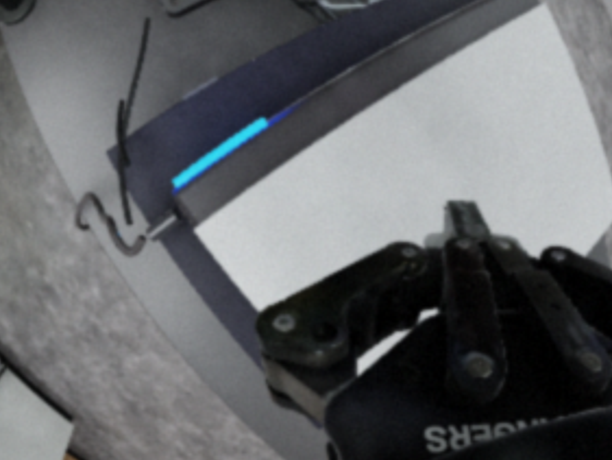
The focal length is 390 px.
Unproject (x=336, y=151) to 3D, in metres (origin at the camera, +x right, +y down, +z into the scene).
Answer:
(0.019, -0.049, 0.242)

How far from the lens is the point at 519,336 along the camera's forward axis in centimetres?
8.2

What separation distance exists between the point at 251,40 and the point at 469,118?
0.22 meters

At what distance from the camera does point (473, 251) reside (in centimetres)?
11.3

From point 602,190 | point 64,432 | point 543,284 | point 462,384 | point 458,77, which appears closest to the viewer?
point 462,384

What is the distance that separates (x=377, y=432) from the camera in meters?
0.07

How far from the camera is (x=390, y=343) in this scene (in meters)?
0.28

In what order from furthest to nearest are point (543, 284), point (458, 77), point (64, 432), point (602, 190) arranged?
point (64, 432)
point (602, 190)
point (458, 77)
point (543, 284)

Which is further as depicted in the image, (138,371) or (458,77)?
(138,371)

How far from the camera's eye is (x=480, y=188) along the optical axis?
271 mm

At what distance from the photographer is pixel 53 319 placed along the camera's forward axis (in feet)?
3.61

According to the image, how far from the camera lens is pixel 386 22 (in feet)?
0.90

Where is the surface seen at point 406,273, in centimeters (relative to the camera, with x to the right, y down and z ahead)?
(3.0, 1.3, 11.3)

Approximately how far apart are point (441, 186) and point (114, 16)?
0.33 metres

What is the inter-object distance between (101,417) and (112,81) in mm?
1347

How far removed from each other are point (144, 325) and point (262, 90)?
44.19 inches

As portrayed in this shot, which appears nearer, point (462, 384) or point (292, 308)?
point (462, 384)

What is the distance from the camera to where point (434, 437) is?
0.202ft

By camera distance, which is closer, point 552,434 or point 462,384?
point 552,434

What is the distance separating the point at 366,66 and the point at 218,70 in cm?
16.5

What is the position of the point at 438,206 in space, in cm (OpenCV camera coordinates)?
(9.4, -1.7, 26.6)

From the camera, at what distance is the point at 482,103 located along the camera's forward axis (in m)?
0.26

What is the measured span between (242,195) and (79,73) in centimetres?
23.1
